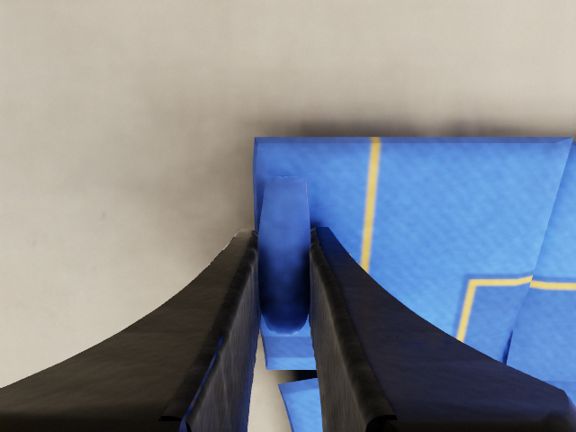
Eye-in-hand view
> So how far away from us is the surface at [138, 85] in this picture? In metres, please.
The camera is 0.125 metres from the surface at [138, 85].
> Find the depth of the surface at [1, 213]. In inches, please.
Maybe 5.2 inches.
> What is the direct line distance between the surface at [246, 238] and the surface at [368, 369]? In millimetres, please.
I'd say 52 millimetres.
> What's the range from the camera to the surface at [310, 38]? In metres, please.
Depth: 0.123 metres.
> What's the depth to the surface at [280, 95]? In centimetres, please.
About 12.6 centimetres.
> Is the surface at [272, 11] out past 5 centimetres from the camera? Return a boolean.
True
